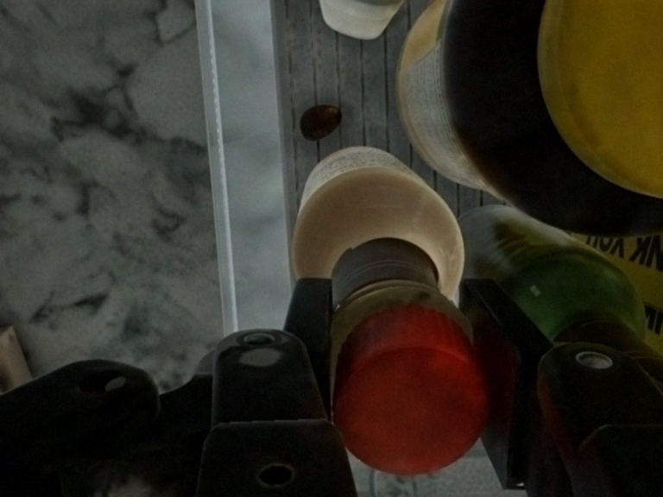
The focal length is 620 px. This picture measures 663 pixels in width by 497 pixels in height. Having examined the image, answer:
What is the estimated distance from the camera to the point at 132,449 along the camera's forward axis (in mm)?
68

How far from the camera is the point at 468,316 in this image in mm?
111

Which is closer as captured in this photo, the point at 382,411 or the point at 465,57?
the point at 382,411

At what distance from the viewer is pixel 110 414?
0.064 m

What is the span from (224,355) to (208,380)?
0.41 inches

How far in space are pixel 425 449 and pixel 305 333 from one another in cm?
2.6

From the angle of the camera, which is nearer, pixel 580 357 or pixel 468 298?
pixel 580 357

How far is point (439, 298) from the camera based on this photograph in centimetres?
10.5

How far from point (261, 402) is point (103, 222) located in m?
0.235

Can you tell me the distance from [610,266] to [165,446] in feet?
0.470

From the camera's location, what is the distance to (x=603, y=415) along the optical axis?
0.062 meters

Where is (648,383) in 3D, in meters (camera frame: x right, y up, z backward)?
(0.035, -0.015, -0.069)

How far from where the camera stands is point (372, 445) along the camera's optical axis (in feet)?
0.307

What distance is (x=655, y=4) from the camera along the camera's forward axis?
0.097 m

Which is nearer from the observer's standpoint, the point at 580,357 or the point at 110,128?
the point at 580,357

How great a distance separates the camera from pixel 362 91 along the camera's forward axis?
0.257m

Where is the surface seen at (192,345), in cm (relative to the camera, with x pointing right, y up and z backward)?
(-6.5, -4.5, -28.9)
